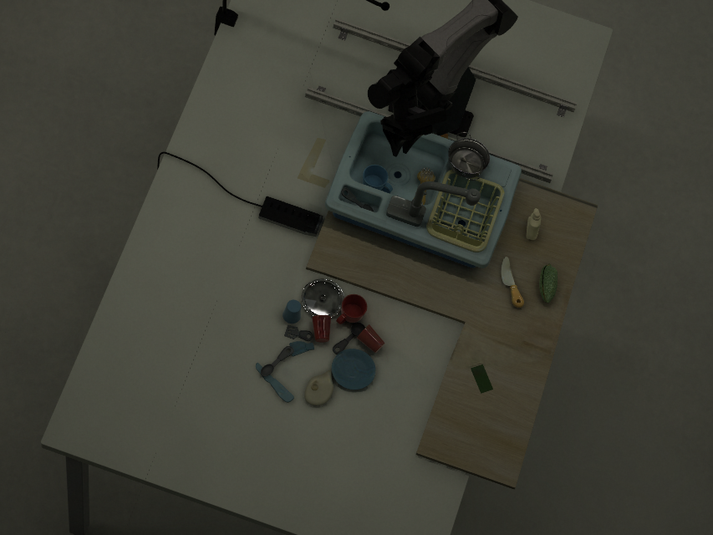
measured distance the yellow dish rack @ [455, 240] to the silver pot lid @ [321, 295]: 0.3 m.
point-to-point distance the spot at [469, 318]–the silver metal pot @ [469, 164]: 0.4 m.
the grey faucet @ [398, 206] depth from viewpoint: 4.6 m.
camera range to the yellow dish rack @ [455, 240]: 4.5 m.
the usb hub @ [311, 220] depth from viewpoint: 4.6 m.
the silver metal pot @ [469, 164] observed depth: 4.6 m.
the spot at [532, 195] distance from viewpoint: 4.7 m.
